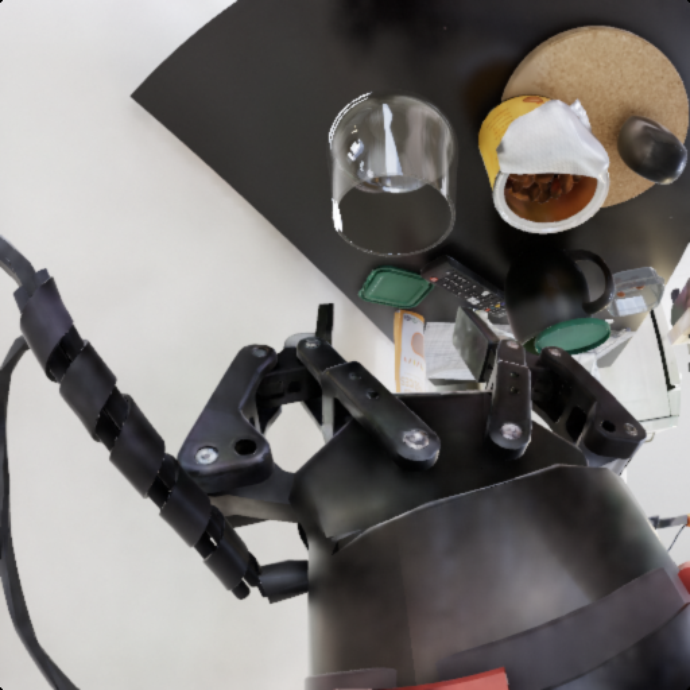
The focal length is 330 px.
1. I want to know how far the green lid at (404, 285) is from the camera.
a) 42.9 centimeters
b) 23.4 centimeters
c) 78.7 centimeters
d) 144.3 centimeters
a
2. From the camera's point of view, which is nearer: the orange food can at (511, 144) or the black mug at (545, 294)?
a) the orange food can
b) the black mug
a
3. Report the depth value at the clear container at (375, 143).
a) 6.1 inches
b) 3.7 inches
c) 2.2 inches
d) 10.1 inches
a
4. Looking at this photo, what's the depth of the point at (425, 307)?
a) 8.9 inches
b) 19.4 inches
b
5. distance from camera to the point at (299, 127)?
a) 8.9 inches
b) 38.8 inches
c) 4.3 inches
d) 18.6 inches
a
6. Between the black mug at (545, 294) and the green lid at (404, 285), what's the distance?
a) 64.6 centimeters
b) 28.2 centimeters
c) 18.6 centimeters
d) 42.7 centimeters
c
